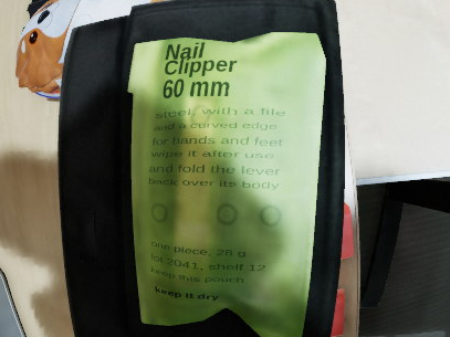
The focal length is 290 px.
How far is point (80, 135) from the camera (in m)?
0.097
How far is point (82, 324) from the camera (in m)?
0.103
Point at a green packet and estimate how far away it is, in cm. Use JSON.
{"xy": [240, 112], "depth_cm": 7.7}
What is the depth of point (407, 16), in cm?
27.2
